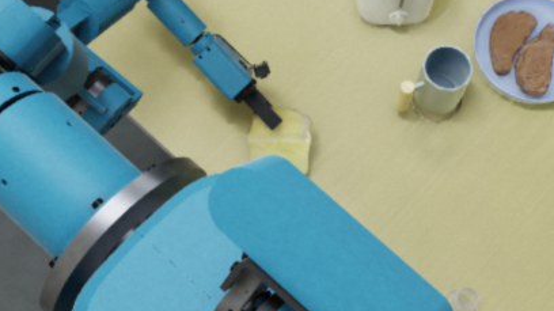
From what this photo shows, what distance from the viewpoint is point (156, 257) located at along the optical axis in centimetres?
67.0

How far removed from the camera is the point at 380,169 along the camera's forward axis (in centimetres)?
153.5

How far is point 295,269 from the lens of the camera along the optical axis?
1.660 ft

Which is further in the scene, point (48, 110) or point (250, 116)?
point (250, 116)

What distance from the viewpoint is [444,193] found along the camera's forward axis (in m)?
1.52

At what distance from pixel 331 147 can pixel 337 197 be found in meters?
0.09

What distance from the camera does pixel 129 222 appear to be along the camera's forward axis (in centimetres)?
72.6

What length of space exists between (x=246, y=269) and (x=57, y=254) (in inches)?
11.19

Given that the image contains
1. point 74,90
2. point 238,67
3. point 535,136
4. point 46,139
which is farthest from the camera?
point 535,136

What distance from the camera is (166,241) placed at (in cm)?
67.4

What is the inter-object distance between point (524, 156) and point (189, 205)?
991 mm

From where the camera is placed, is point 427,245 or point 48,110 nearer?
point 48,110

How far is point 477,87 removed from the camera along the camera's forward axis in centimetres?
159.1

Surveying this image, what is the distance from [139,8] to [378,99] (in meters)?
0.45

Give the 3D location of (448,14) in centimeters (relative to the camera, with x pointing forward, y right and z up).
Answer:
(164.1, 30.8, 25.3)

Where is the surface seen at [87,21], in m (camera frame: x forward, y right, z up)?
(1.278, -0.255, 0.181)

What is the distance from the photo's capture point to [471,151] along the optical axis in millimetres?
1548
